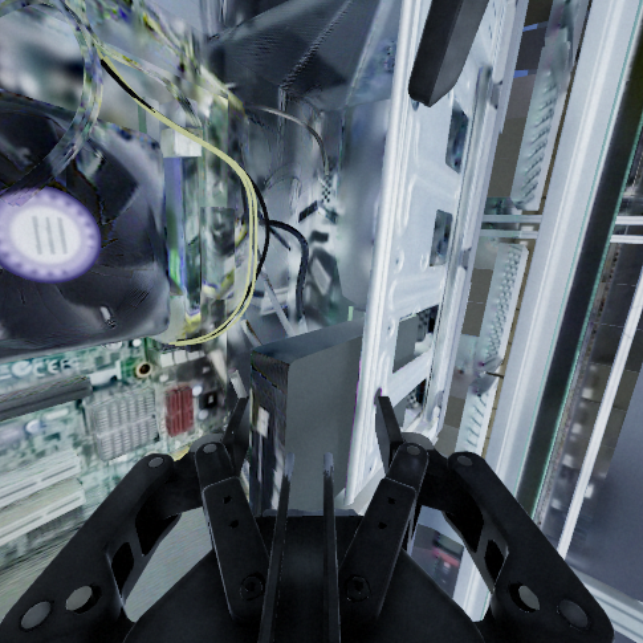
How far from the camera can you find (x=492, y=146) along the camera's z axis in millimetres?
241

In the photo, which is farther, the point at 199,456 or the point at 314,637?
the point at 199,456

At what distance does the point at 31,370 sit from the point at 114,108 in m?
0.139

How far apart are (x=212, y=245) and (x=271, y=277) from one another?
0.296ft

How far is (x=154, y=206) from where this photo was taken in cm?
13.1

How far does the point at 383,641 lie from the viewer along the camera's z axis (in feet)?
0.234

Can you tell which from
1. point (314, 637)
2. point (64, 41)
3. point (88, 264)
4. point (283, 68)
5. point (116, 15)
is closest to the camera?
point (314, 637)

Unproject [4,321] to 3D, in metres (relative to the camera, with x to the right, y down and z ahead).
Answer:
(-0.105, 0.000, 0.107)

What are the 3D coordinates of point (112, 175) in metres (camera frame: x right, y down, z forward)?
(-0.080, -0.056, 0.124)

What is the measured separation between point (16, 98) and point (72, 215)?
33mm

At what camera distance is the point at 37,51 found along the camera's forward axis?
5.50 inches

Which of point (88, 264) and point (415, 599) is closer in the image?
point (415, 599)

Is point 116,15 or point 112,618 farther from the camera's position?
point 116,15

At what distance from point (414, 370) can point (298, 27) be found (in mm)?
230

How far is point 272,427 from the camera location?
149mm

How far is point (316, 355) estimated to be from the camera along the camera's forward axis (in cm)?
15.1

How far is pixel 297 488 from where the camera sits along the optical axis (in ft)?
0.529

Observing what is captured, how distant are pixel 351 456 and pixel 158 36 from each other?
0.869ft

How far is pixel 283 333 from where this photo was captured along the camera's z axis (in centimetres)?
32.9

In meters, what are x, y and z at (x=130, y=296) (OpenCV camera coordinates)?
(-0.084, -0.011, 0.142)

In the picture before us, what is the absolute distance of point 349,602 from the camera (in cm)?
7.3

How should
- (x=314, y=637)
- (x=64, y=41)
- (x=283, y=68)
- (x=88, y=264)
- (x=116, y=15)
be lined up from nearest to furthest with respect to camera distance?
(x=314, y=637), (x=88, y=264), (x=64, y=41), (x=116, y=15), (x=283, y=68)

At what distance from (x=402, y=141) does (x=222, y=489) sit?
163mm
